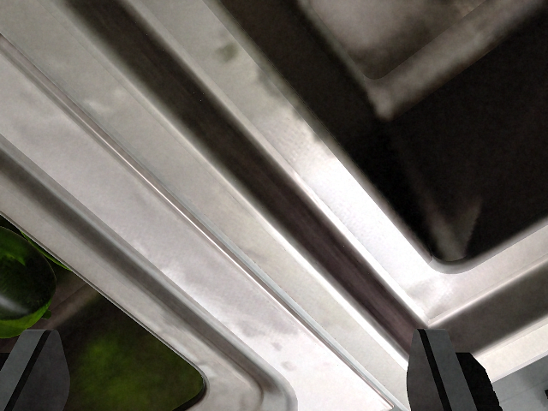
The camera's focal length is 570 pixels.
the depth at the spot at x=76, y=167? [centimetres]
I'd estimate 23.6cm.

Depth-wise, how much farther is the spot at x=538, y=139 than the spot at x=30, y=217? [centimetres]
The spot at x=538, y=139 is farther by 5.8cm.

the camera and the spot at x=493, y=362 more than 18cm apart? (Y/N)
Y

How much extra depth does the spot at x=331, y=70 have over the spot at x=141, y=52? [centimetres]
I'd say 17.9cm.

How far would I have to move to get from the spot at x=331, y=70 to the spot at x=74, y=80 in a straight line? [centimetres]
About 22.3cm, straight-line.

